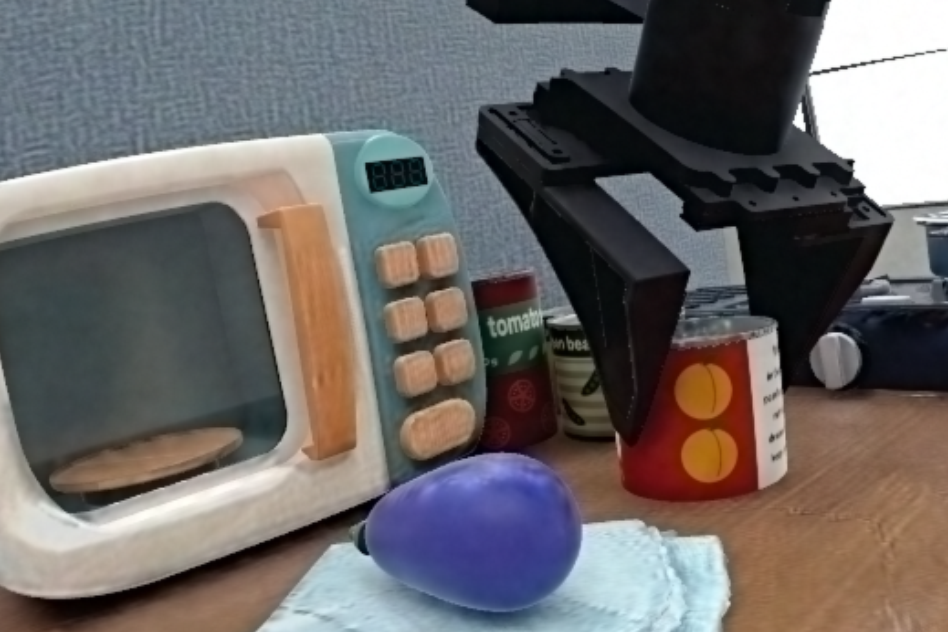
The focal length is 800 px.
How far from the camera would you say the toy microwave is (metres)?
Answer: 0.293 m
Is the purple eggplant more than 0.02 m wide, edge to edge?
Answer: Yes
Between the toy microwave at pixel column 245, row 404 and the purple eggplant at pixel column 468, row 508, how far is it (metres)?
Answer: 0.138 m
